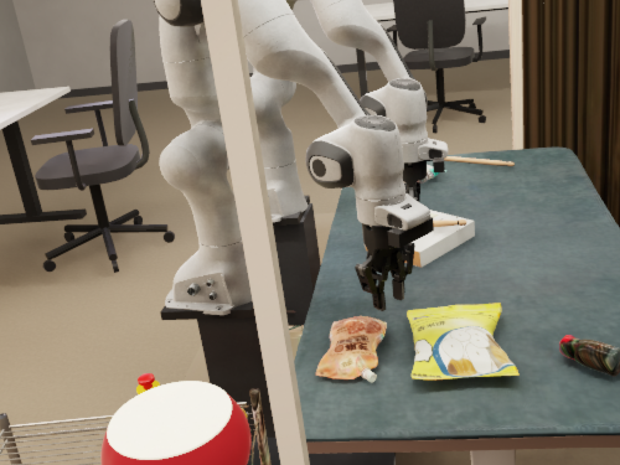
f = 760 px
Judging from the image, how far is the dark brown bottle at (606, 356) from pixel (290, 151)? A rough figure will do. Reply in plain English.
Just about 1.1 meters.
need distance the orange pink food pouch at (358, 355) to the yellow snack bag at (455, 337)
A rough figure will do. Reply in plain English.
roughly 0.2 meters
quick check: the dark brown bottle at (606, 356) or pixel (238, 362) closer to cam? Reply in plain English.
Looks like the dark brown bottle at (606, 356).
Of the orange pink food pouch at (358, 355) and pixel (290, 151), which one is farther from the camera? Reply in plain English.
Pixel (290, 151), by depth.
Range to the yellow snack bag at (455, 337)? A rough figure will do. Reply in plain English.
It's roughly 1.4 meters from the lens.
